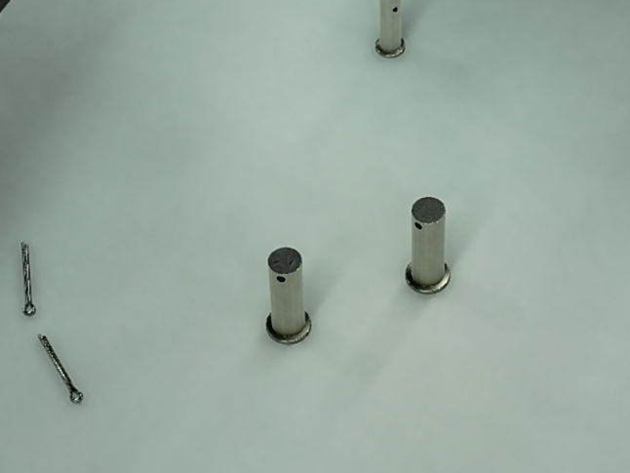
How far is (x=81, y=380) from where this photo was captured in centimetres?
157.8

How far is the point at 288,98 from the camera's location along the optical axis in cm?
170.2

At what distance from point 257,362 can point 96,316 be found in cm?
10.2

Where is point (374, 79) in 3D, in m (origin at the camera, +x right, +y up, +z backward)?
(0.038, 0.098, -1.710)

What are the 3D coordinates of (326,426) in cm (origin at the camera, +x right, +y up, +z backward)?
(0.6, -10.8, -155.5)

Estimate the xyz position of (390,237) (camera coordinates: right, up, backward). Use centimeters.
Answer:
(4.5, -0.1, -163.5)

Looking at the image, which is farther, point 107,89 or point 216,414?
point 107,89

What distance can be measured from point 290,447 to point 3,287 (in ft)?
0.675

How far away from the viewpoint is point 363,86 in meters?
1.707

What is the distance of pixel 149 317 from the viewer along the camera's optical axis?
1.604 metres

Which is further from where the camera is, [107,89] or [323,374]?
[107,89]

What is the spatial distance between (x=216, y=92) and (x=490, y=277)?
22.1cm

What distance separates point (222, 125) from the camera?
5.546 ft

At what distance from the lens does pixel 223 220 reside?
64.79 inches

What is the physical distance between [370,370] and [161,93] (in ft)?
0.810

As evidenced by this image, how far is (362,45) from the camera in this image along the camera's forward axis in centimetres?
172.7

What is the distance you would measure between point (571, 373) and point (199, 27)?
1.143ft

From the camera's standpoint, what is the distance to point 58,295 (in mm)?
1615

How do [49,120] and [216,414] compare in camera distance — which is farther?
[49,120]

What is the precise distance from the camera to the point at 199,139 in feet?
5.525

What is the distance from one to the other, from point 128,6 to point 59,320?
0.248 metres
